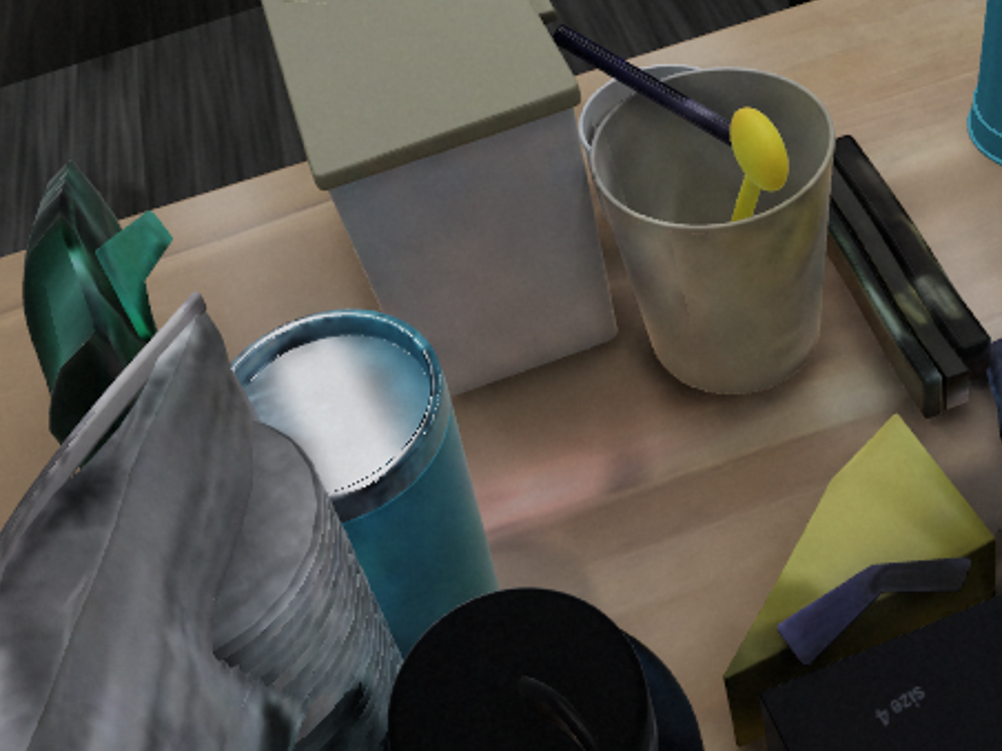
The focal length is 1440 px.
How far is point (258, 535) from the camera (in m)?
0.36
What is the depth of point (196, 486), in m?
0.35
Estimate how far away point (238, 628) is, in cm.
34.2
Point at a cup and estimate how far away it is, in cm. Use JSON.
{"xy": [712, 300], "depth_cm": 59.3}
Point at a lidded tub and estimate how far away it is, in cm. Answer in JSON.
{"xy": [415, 21], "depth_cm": 63.2}
